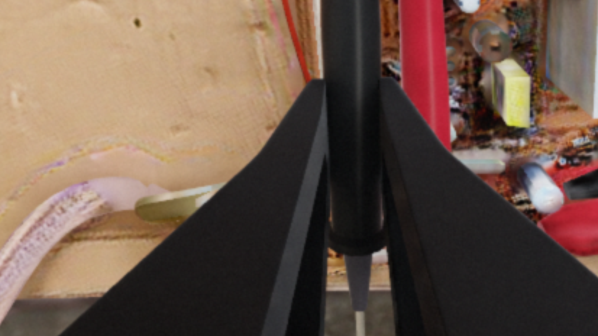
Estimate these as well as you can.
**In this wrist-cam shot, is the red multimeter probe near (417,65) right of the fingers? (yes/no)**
Yes.

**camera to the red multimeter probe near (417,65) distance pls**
0.139 m.

